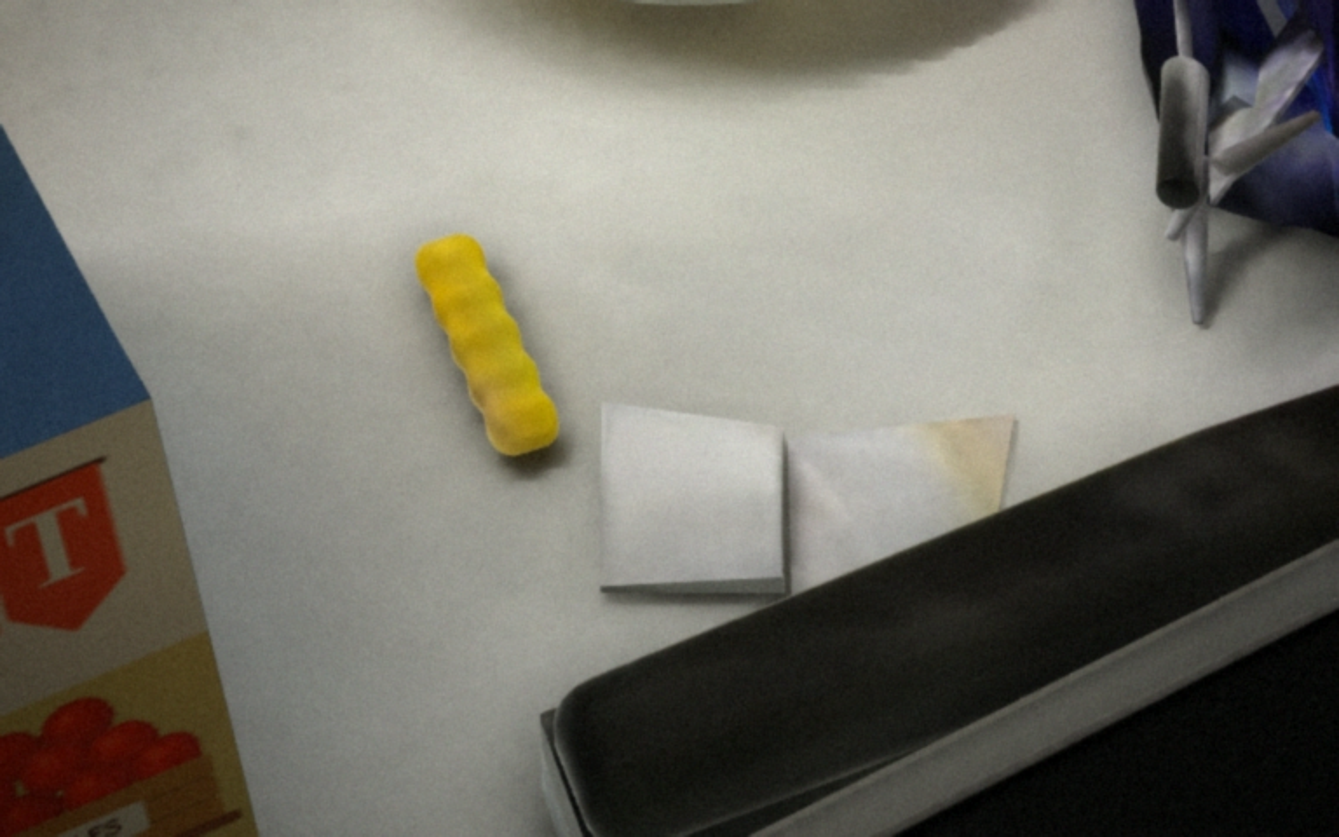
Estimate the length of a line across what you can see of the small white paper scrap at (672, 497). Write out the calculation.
True size: about 3.3 cm
Endpoints: (599, 497), (782, 497)
Apparent size = 782 - 599 = 183 px
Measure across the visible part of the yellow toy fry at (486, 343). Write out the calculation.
True size: about 1.3 cm
Endpoints: (453, 358), (519, 329)
Apparent size = sqrt((519 - 453)^2 + (358 - 329)^2) = 72 px
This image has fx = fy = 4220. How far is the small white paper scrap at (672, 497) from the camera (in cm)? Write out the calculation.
Distance from the camera = focal length * true size / apparent size = 4220 * 3.3 / 183 = 76.1 cm
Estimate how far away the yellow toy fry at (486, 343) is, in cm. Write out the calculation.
Distance from the camera = focal length * true size / apparent size = 4220 * 1.3 / 72 = 76.2 cm
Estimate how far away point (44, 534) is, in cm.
58.1
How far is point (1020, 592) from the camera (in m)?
0.68
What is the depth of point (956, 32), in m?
0.84
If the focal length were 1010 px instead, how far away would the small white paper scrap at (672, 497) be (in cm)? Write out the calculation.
Distance from the camera = focal length * true size / apparent size = 1010 * 3.3 / 183 = 18.2 cm
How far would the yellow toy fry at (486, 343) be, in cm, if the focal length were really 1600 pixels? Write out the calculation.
Distance from the camera = focal length * true size / apparent size = 1600 * 1.3 / 72 = 28.9 cm
